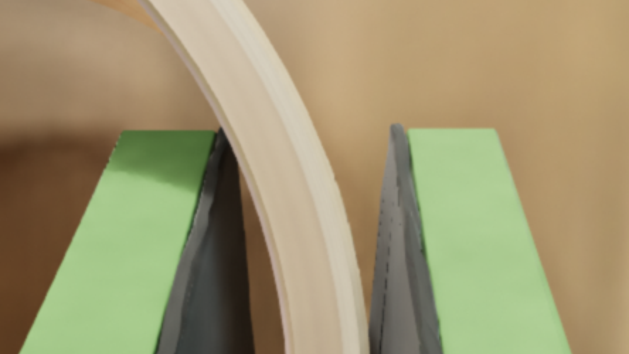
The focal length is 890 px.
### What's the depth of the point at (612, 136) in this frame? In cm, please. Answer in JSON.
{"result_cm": 11}

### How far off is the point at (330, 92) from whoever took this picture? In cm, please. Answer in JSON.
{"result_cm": 11}

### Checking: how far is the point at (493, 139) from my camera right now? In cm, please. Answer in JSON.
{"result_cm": 7}

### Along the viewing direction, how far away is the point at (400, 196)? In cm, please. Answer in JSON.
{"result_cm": 6}

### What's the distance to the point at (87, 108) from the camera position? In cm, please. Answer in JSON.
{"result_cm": 12}

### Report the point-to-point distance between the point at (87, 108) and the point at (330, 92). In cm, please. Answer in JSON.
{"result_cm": 3}

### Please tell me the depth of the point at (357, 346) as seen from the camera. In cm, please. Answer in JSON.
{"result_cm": 5}

